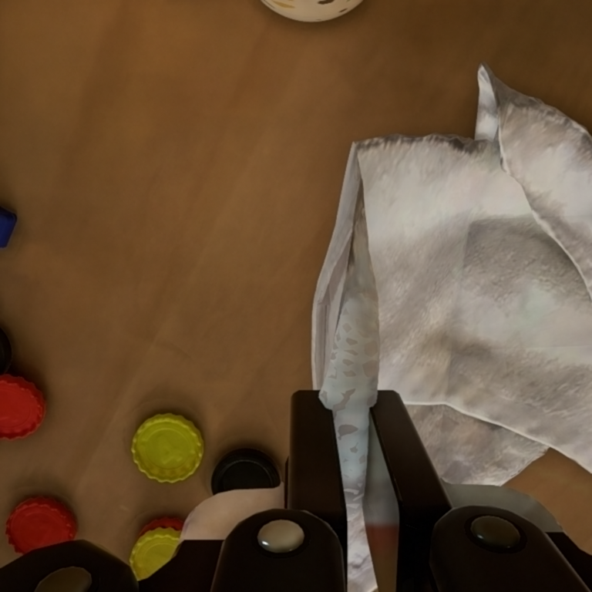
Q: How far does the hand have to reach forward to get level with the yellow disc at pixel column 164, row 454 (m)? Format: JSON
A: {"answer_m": 0.124}
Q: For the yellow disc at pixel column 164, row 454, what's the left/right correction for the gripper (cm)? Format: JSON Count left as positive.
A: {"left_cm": 6.8}
